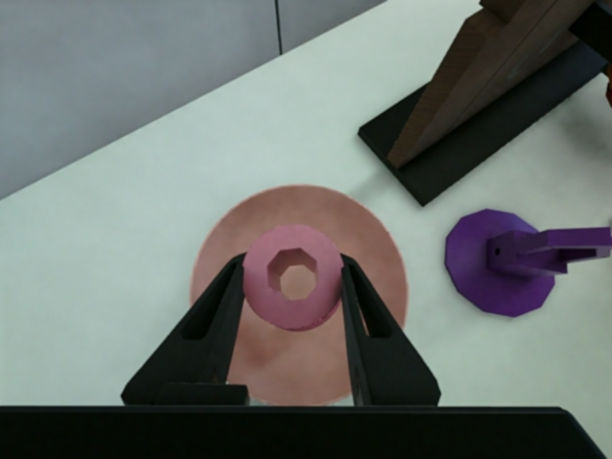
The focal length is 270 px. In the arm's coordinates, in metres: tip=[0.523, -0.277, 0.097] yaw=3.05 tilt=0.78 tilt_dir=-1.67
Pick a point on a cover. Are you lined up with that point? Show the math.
Cover: pixel (511, 262)
Spot straight below the gripper: (299, 282)
Error right in the image: about 0.168 m
Error up in the image: about 0.011 m
Image right, in the arm's axes = (cos(yaw), sin(yaw)) = (cos(3.05), sin(3.05)) = (-0.996, 0.091)
Image up, in the arm's axes = (-sin(yaw), cos(yaw)) = (-0.091, -0.996)
Move = error right * image right + error up * image up = 0.168 * (-0.996, 0.091) + 0.011 * (-0.091, -0.996) = (-0.168, 0.004) m
Target = tip + move = (0.523, -0.277) + (-0.168, 0.004) = (0.355, -0.273) m
Distance to move = sqrt((-0.168)^2 + 0.004^2) = 0.168 m
Lined up (within 0.02 m)? 0.168 >= 0.02, so no
